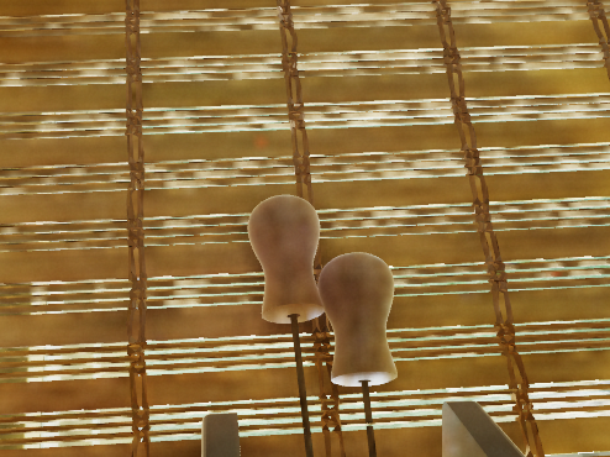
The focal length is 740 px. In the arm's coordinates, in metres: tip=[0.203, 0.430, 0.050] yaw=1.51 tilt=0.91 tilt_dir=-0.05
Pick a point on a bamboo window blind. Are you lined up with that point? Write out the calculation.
Bamboo window blind: pixel (446, 30)
Where the gripper would land if it went straight down: (323, 309)
Gap right in the image ~ 0.052 m
Gap up in the image ~ -0.014 m (measured parallel to the ground, though from here the point appears above the landing spot)
Image right, in the arm's axes = (cos(yaw), sin(yaw)) = (cos(1.51), sin(1.51)) = (0.061, 0.998)
Image up, in the arm's axes = (-sin(yaw), cos(yaw)) = (-0.998, 0.061)
Move = gap right * image right + gap up * image up = 0.052 * (0.061, 0.998) + (-0.014) * (-0.998, 0.061) = (0.017, 0.051) m
New position = tip + move = (0.203, 0.430) + (0.017, 0.051) = (0.220, 0.481) m
Length of the move = sqrt(0.017**2 + 0.051**2) = 0.054 m
Lined up (within 0.02 m)? 0.054 >= 0.02, so no
